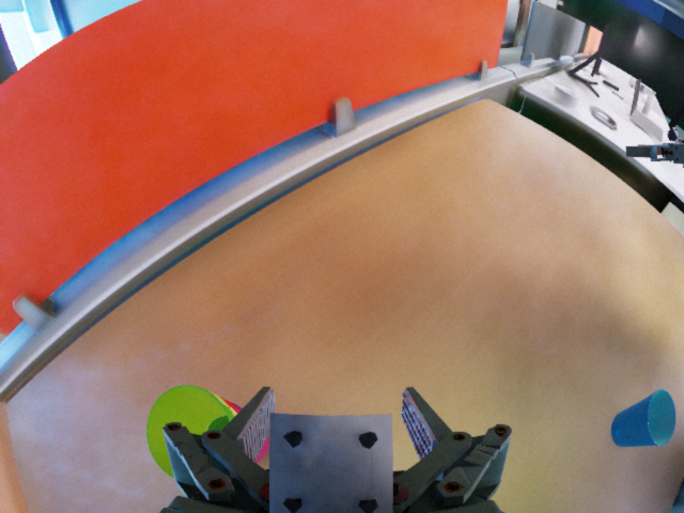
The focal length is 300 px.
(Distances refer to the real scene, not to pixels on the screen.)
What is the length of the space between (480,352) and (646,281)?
0.450 m

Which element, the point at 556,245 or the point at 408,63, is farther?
the point at 408,63

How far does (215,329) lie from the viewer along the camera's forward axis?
0.372 metres

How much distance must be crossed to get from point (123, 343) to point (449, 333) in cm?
47.7

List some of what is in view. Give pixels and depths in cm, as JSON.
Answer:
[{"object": "blue plastic cup", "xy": [622, 430], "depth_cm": 21.6}]

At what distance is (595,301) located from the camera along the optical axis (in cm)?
36.4

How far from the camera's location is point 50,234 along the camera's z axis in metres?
0.281

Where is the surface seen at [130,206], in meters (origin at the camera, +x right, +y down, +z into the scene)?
(-0.323, -0.076, 0.368)

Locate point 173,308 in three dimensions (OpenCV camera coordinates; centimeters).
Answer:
(-25.4, 7.8, 39.2)

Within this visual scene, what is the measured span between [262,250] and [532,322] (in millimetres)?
422

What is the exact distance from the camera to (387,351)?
13.79 inches

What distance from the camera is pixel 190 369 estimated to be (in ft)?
1.108

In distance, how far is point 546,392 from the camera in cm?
29.5

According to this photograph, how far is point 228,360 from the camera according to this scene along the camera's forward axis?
0.346m

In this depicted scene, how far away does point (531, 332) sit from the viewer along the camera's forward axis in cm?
34.8

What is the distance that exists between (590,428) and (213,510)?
0.454 metres

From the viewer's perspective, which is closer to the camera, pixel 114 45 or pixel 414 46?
pixel 114 45

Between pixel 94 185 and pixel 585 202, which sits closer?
pixel 94 185
